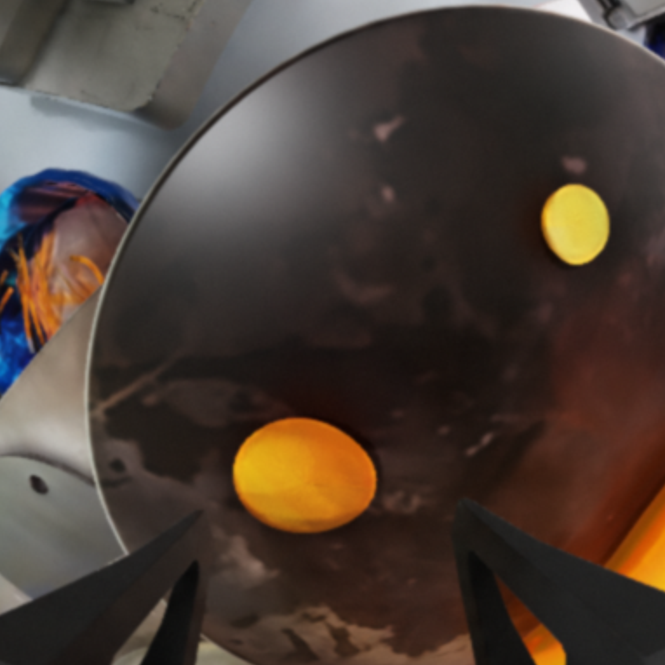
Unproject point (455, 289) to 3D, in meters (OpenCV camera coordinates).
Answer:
(0.036, -0.013, 0.118)

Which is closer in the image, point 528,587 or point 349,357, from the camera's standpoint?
point 528,587

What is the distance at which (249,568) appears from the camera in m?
0.147

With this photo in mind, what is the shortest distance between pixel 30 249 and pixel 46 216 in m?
0.061

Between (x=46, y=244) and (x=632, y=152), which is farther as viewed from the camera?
(x=46, y=244)

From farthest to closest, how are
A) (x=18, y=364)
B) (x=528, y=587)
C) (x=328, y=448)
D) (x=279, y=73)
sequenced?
(x=18, y=364), (x=328, y=448), (x=279, y=73), (x=528, y=587)

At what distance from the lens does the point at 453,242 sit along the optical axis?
0.373 feet

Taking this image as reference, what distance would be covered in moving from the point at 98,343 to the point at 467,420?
0.123 metres

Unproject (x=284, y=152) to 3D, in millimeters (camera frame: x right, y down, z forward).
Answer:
(-13, -49, 106)

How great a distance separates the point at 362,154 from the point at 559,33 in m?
0.080

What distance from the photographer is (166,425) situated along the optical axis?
0.128m

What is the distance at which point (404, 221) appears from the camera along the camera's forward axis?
0.112 metres

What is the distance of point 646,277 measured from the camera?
11.7 cm

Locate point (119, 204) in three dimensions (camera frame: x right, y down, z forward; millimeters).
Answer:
(-255, -160, 441)

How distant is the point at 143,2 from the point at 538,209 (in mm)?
734

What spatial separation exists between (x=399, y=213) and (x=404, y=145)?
19 millimetres

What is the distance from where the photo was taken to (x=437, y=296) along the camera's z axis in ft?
0.388

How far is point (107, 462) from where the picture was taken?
0.132 meters

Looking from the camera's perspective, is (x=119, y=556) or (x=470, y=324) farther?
(x=119, y=556)

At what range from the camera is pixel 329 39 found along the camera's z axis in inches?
3.80

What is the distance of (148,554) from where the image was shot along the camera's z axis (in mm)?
71

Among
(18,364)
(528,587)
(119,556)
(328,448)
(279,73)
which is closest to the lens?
(528,587)

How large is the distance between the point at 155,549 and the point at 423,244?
10.3 cm
